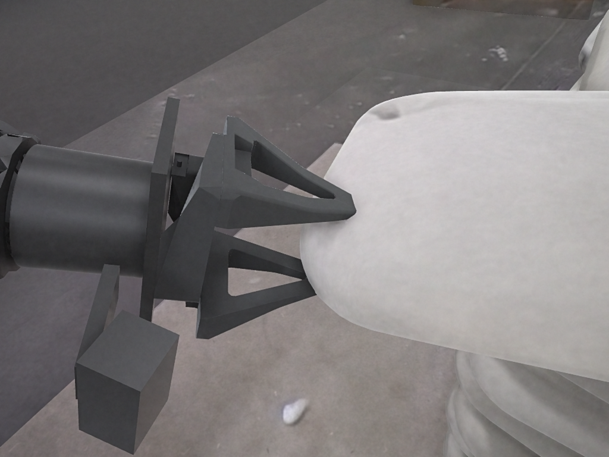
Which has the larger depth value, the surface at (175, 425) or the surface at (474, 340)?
surface at (175, 425)
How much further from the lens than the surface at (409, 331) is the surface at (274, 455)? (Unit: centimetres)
81
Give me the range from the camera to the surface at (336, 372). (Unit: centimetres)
117
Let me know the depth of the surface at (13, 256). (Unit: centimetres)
20
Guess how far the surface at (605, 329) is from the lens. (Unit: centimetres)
18
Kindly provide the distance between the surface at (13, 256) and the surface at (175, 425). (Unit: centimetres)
105
